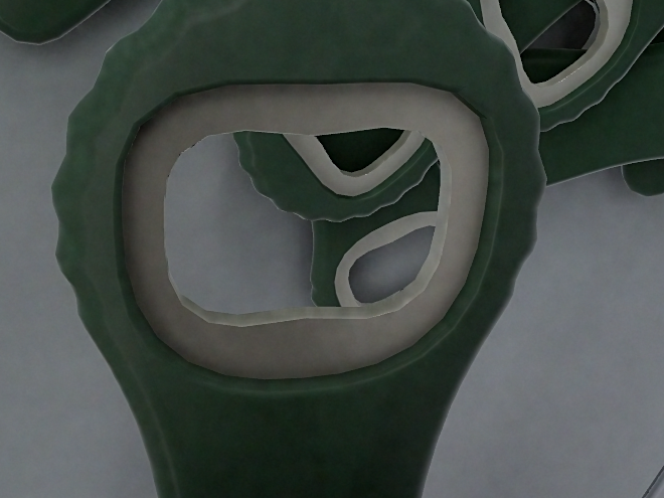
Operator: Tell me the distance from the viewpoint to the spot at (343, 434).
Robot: 79 mm.
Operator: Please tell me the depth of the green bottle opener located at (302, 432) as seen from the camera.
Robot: 78 mm.
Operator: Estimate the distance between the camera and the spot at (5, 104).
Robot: 144 mm.
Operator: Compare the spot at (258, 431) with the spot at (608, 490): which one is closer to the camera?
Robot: The spot at (258, 431).
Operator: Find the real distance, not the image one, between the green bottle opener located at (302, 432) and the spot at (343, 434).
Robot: 4 mm.
